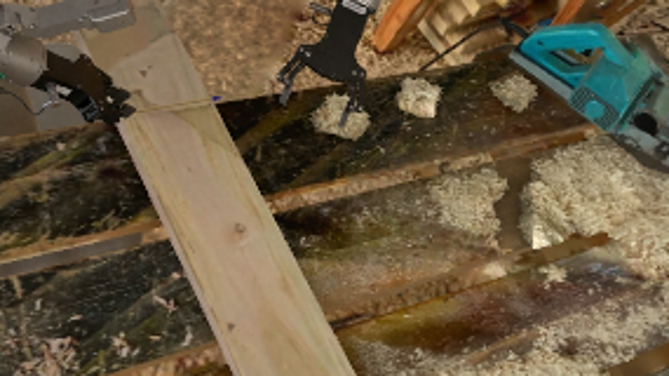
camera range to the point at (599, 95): 117.5 cm
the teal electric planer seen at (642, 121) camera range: 122.1 cm
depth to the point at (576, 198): 115.5 cm
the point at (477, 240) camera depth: 109.4 cm
